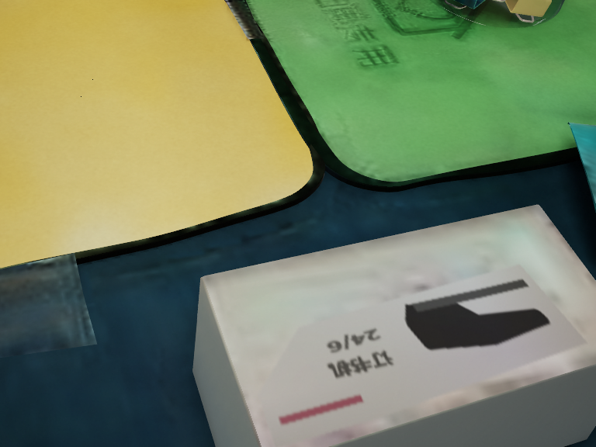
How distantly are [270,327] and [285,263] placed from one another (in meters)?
0.027

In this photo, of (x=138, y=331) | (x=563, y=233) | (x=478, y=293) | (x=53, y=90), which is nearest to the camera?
(x=478, y=293)

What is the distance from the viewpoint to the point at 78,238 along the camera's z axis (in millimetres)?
339

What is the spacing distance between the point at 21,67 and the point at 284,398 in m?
0.259

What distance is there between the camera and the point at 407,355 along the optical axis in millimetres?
249

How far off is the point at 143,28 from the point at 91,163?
11.1 cm

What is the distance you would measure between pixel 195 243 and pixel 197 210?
0.055ft

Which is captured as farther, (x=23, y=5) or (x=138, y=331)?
(x=23, y=5)

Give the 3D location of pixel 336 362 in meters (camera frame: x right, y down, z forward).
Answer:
(0.011, 0.041, 0.246)

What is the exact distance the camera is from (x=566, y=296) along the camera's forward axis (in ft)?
0.891

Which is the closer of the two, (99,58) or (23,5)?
(99,58)

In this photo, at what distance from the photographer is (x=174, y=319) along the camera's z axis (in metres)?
0.318

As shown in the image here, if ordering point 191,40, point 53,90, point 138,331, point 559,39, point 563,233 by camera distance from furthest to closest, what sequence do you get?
point 559,39, point 191,40, point 53,90, point 563,233, point 138,331

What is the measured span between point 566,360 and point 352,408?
0.070 m

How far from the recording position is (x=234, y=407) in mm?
245

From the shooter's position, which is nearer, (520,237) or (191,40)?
(520,237)

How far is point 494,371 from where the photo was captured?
248 mm

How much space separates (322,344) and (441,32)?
27.5 centimetres

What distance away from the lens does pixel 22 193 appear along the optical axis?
1.162 feet

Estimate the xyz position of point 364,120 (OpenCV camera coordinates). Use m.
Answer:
(0.033, -0.051, 0.409)

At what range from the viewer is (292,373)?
242mm

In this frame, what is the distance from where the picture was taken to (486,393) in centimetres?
24.3

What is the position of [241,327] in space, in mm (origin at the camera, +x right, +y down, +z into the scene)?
(-17, 32, 251)
